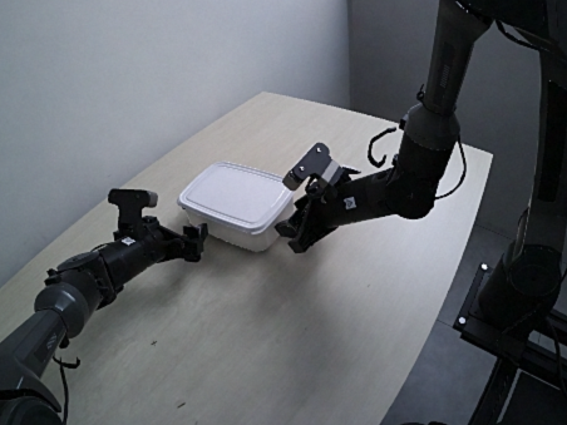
Is the spot at x=23, y=265 more remote from the camera than the spot at x=158, y=139? Return a boolean.

false

From this vantage point, how far off is the white container seen at x=240, y=240? Answer in m. Number only.

0.532

Does the camera see the spot at x=257, y=413 from a shorter distance than the spot at x=506, y=125? Return a boolean.

true

the camera and the spot at x=217, y=248 less than 0.3 metres apart? Return a boolean.

false

The spot at x=359, y=75 closer than 1 metre to the lens? Return a boolean.

false

How far into the scene is the spot at x=323, y=273, counting from the camera? Answer in m. Number only.

0.497

Calculate the distance from the spot at x=217, y=248 to the white container seen at x=240, y=240. Answer in m. Number only.

0.050

